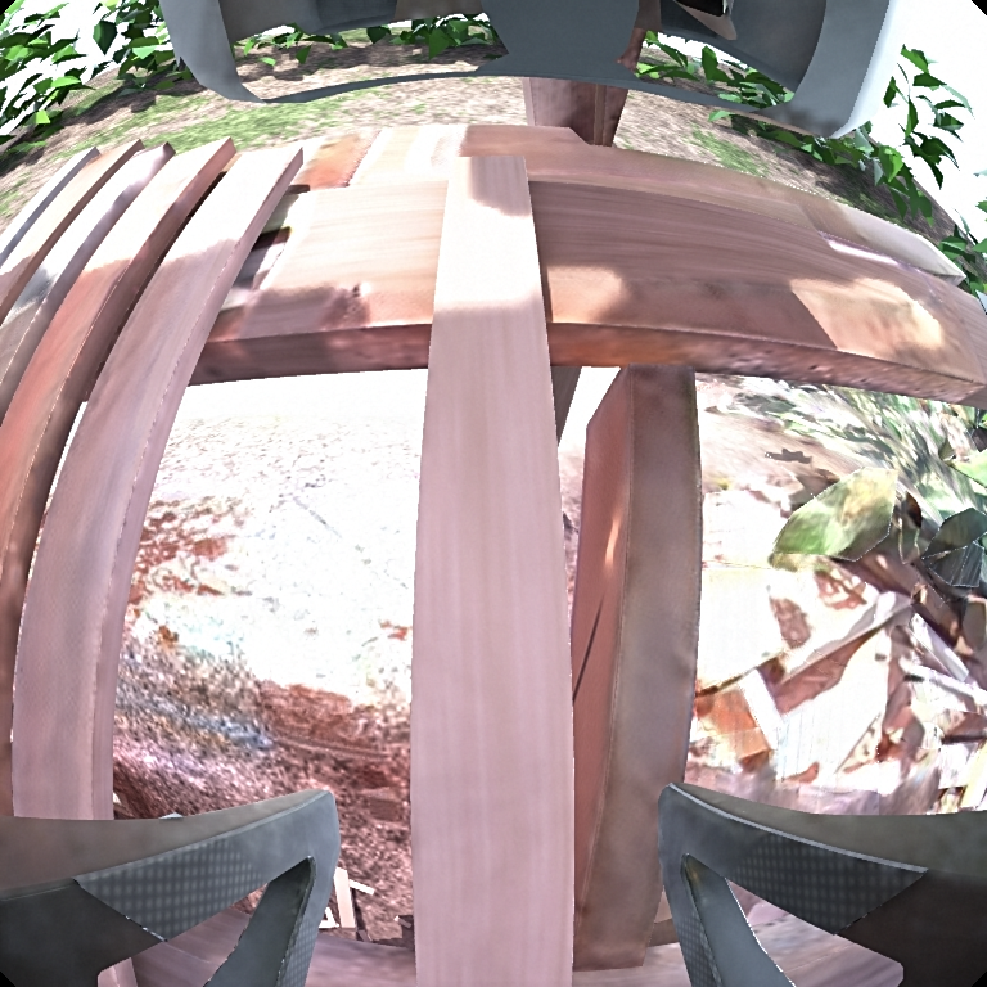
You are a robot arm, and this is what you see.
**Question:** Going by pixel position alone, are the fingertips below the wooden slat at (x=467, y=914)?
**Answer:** No.

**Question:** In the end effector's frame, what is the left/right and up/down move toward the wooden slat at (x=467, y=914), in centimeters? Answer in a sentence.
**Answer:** It's 0.7 cm to the left and 3.6 cm down in the gripper's frame.

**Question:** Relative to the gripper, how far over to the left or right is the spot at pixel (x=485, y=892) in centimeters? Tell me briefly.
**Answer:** About 0.3 cm to the left.

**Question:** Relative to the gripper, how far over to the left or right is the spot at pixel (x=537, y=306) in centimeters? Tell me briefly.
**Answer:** About 1.3 cm to the right.

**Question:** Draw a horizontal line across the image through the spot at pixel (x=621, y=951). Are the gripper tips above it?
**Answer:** Yes.

